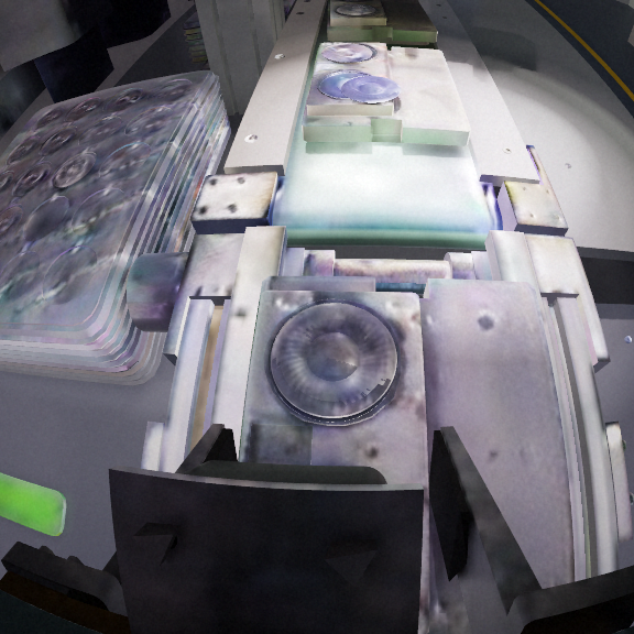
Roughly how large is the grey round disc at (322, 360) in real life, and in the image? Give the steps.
True span ≈ 4.5 cm
Opposite edges: (271, 360), (397, 360)
Span in pixels = 397 - 271 = 126 px
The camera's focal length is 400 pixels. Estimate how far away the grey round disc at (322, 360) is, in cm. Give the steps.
Depth = focal length · true span / span in pixels = 400 · 4.5 / 126 = 14.3 cm
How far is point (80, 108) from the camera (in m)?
0.344
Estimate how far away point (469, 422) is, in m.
0.142
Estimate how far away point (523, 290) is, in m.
0.171
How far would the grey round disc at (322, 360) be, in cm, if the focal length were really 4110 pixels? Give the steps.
Depth = focal length · true span / span in pixels = 4110 · 4.5 / 126 = 146.8 cm
